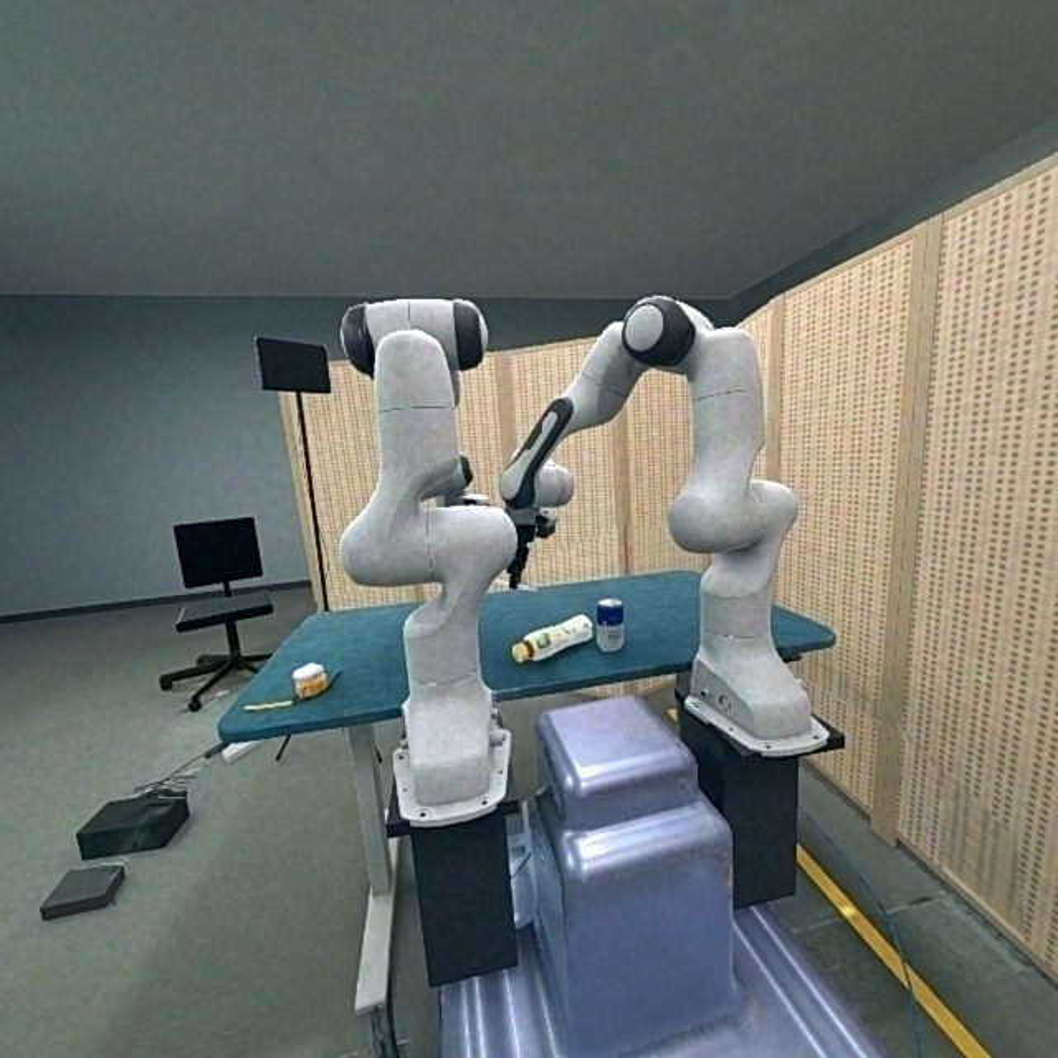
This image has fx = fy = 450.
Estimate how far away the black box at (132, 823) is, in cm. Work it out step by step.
Actual size: about 19.7 cm
Edges: (128, 798), (137, 852)
Apparent size = sqrt((137 - 128)^2 + (852 - 798)^2) = 55 px
Distance from the camera = focal length * actual size / apparent size = 450 * 19.7 / 55 = 161.2 cm
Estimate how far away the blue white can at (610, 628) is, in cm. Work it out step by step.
Actual size: about 12.7 cm
Edges: (610, 598), (610, 652)
Apparent size = 652 - 598 = 54 px
Distance from the camera = focal length * actual size / apparent size = 450 * 12.7 / 54 = 105.8 cm
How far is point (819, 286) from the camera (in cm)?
140.1
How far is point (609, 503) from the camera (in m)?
2.031
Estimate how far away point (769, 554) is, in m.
0.727
